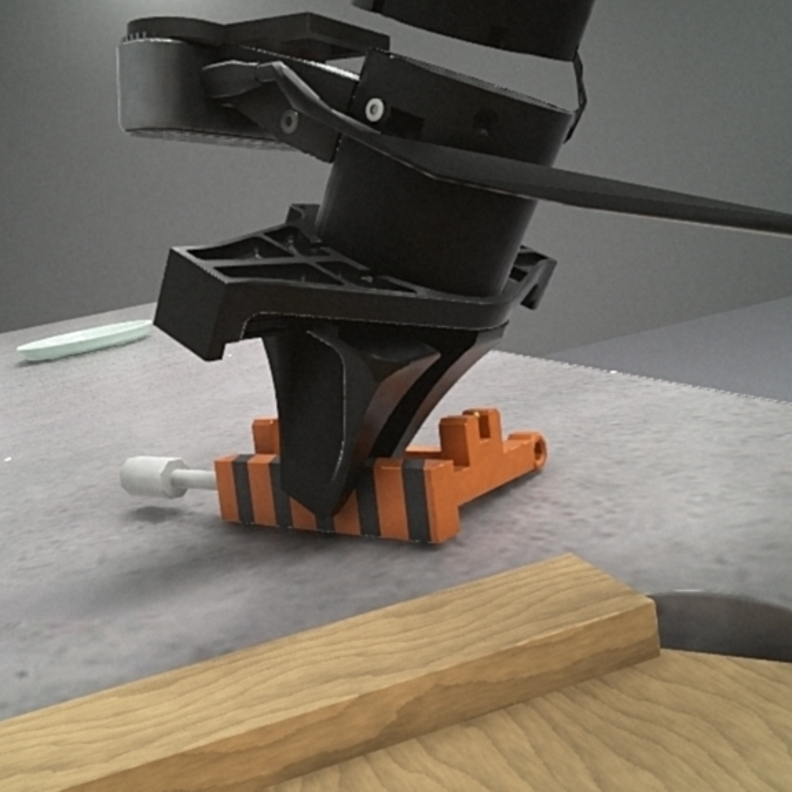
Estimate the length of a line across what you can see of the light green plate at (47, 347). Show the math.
Actual size ≈ 17.7 cm
Opposite edges: (20, 354), (149, 328)
Size in pixels = √((149 - 20)² + (354 - 328)²) = 132 px
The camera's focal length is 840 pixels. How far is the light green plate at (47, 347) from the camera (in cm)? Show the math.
Depth = focal length · actual size / size in pixels = 840 · 17.7 / 132 = 112.6 cm
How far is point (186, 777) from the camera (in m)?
0.16
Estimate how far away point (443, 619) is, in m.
0.19
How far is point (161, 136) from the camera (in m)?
0.25
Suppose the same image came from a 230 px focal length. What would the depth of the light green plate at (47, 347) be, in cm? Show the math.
Depth = focal length · actual size / size in pixels = 230 · 17.7 / 132 = 30.8 cm
